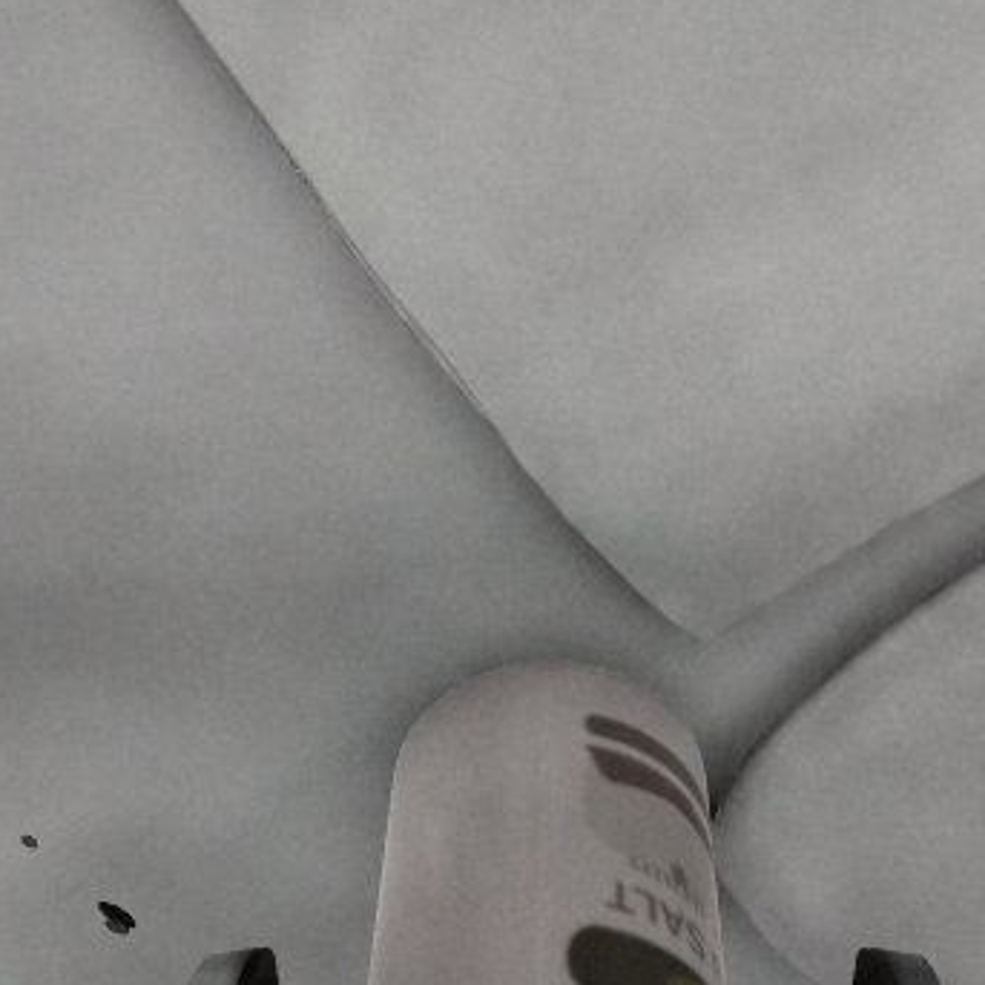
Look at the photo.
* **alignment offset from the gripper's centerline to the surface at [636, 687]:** 9 mm to the right; 14 mm up
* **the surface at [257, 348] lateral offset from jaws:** 35 mm to the left
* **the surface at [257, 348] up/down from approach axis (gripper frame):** 60 mm up
